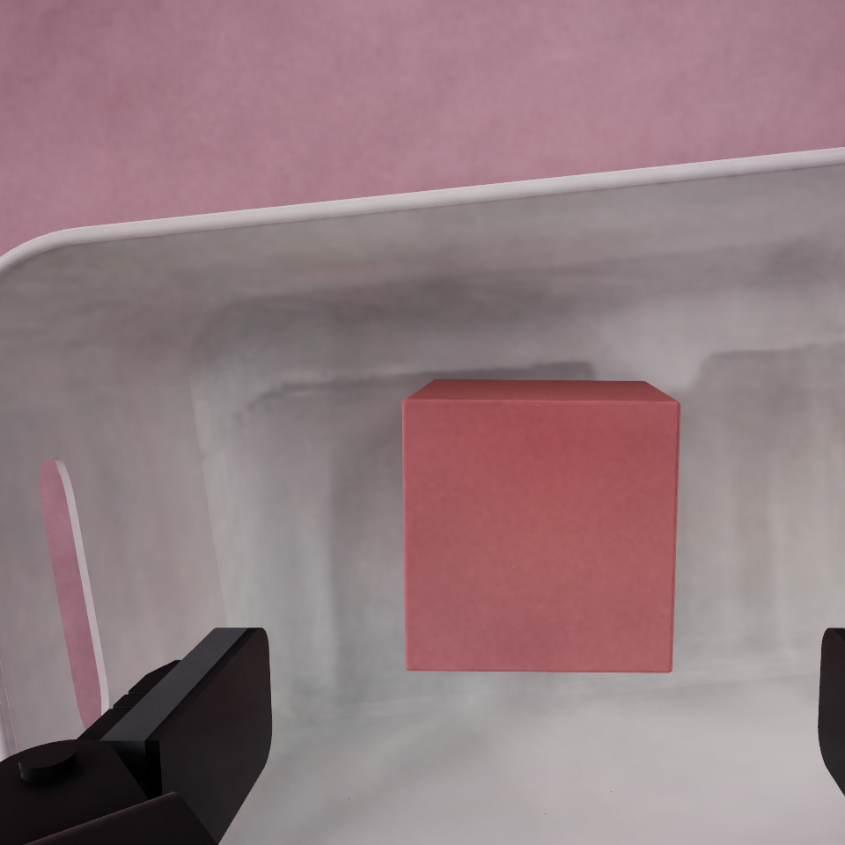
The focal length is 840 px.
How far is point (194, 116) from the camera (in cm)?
27.1
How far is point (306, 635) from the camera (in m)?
0.291
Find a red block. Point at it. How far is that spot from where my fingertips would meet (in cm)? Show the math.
Where the fingertips would meet: at (544, 670), depth ≈ 13.6 cm
Red block: at (522, 477), depth ≈ 21.6 cm
Forward = object depth - fingertip depth = 21.6 - 13.6 = 8.0 cm
Right of the fingertips ≈ -0.5 cm
Down from the fingertips ≈ -2.6 cm
Total distance = √(forward² + right² + down²) = √(8.0² + (-0.5)² + (-2.6)²) = 8.4 cm
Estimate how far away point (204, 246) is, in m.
0.184
